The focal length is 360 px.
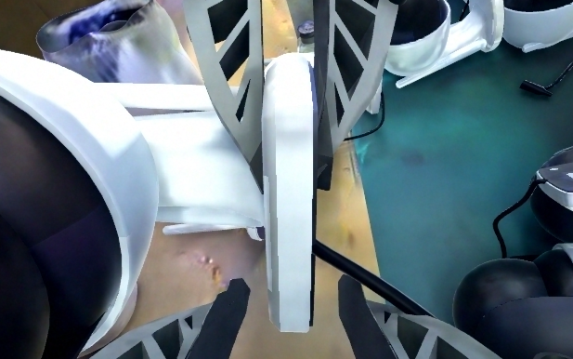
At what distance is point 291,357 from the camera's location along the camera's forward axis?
34.9 cm

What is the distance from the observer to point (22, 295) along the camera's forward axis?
0.08 m

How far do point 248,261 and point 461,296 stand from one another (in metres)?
0.23

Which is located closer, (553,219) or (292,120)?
(292,120)

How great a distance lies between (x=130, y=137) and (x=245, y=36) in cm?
5.3

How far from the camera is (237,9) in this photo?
0.12m

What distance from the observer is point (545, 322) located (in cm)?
23.2

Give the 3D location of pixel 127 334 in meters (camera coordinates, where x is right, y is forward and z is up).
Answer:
(-0.035, 0.080, -0.034)

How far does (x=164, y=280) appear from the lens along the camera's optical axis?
1.442ft

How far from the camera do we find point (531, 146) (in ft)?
1.37

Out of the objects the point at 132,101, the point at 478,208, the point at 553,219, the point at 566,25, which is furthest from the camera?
the point at 566,25

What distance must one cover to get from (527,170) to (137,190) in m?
0.43

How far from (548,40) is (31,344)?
59.1 centimetres

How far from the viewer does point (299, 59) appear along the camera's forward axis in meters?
0.11

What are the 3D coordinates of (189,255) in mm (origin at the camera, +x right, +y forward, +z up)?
(-120, 451, -94)

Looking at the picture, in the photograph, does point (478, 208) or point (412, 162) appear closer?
point (478, 208)

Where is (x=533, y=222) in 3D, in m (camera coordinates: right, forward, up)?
(0.253, 0.367, -0.044)

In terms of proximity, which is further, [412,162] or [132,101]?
[412,162]

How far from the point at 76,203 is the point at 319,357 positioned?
30.8 cm

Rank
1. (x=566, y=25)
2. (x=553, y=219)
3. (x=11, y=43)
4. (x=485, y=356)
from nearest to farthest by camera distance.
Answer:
(x=485, y=356) < (x=553, y=219) < (x=566, y=25) < (x=11, y=43)

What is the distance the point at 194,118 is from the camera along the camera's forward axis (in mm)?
150

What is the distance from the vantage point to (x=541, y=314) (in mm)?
234
